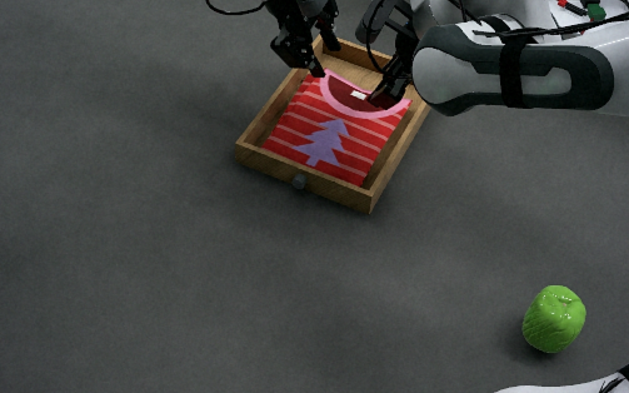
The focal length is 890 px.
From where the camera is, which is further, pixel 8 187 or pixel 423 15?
pixel 8 187

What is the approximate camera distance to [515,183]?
1302 millimetres

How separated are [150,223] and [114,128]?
194 mm

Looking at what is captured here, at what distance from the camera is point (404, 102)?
1.365m

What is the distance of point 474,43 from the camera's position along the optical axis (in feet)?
3.061

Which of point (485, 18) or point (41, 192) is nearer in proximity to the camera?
point (485, 18)

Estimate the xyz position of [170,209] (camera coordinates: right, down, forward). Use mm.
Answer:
(-198, 18, 1232)

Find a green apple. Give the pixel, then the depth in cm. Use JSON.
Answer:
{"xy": [543, 332], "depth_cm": 107.2}

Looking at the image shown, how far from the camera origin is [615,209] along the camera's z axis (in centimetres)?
128.0

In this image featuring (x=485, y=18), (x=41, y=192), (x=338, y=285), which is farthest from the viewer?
(x=41, y=192)

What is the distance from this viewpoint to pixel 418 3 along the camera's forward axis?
109.9 cm

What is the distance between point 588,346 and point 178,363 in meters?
0.513

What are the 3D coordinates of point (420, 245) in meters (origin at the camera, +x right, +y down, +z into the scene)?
(0.145, 0.067, 1.215)

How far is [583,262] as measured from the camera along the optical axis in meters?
1.213

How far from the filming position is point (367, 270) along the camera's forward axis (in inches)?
46.55

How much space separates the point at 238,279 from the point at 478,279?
12.50 inches

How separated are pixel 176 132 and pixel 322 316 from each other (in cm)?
38.3

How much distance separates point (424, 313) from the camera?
3.751 ft
